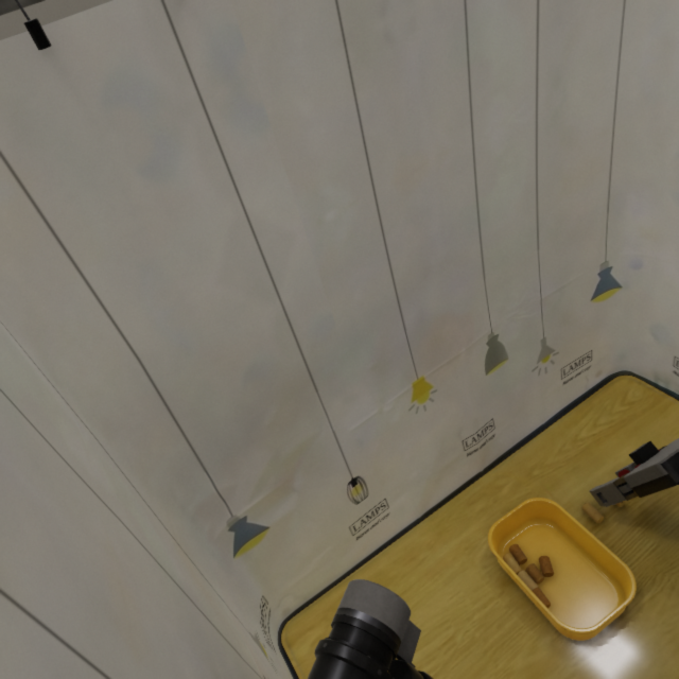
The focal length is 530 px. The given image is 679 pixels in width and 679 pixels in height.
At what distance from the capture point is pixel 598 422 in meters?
1.249

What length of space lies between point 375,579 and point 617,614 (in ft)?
1.463

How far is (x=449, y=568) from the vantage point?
1.082 meters

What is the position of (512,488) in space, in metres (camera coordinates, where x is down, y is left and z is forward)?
(0.329, -0.382, 1.178)

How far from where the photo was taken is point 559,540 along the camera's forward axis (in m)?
1.064

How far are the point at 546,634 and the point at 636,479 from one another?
321 mm

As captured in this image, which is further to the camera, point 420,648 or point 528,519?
point 528,519

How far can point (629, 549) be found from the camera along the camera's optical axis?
1022 millimetres

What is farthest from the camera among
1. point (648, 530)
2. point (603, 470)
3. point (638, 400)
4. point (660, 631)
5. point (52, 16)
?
point (52, 16)

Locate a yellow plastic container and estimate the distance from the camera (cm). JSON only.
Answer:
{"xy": [594, 569], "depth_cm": 100.8}

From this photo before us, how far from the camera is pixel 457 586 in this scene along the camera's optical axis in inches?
41.38

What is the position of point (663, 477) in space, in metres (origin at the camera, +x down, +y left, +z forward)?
(0.220, -0.516, 0.850)

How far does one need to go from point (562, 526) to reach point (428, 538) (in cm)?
27.2

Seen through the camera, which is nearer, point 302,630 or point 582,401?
point 302,630

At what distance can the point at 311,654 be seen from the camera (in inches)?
40.34

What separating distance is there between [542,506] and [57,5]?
192.9 cm

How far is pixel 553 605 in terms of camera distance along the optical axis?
980mm

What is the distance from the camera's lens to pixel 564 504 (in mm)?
1121
